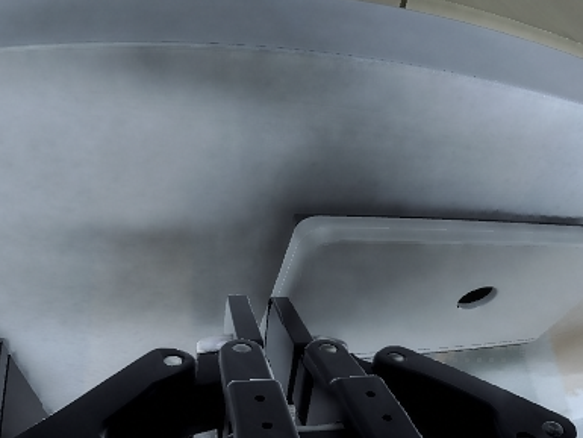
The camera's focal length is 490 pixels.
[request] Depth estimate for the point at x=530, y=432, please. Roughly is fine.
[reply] ~4 inches
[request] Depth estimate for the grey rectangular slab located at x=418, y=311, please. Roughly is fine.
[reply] ~8 inches
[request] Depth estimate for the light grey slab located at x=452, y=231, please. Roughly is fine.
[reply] ~7 inches
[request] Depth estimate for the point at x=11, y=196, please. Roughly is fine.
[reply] ~6 inches
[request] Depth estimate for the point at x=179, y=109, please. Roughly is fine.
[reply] ~6 inches
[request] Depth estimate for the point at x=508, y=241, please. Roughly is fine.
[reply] ~7 inches
